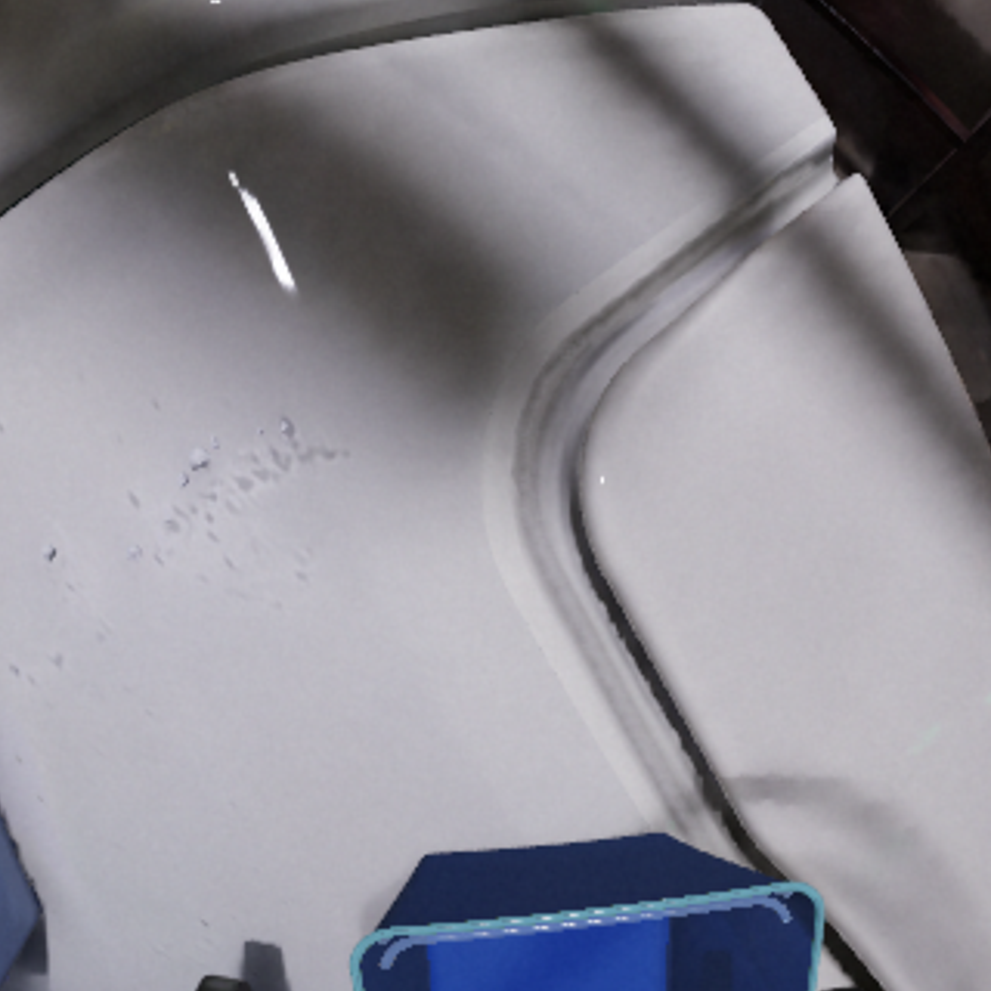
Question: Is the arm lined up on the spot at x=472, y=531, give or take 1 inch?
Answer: No

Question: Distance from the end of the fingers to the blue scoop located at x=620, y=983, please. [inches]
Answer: 1.4

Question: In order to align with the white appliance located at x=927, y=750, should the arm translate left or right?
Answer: right

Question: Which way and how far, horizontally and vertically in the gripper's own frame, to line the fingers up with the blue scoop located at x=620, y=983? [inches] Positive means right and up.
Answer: [0.6, -1.0]

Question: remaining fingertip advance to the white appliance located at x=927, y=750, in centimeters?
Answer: 6.3

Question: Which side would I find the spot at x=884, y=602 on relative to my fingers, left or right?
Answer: right

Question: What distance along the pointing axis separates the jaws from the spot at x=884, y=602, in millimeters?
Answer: 73

